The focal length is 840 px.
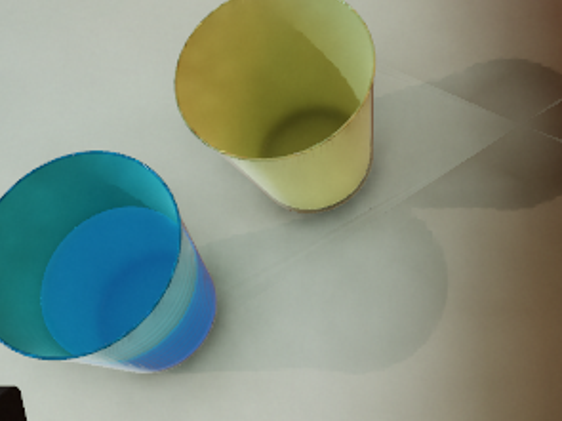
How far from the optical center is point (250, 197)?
0.387m

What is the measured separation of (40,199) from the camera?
0.328 m

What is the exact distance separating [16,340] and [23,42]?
0.204 metres

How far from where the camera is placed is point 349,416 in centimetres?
33.9

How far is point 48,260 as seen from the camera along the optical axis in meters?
0.345

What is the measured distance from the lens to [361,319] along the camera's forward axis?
0.353m

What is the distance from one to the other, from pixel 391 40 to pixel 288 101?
0.202 ft

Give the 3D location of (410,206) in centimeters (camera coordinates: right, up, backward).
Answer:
(5.7, 0.2, -36.7)

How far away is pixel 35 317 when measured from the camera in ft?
1.087

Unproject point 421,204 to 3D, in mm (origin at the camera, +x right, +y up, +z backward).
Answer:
(62, 3, -366)

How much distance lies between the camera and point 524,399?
1.067ft

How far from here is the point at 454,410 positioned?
0.330 metres

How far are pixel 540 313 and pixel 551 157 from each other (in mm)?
71
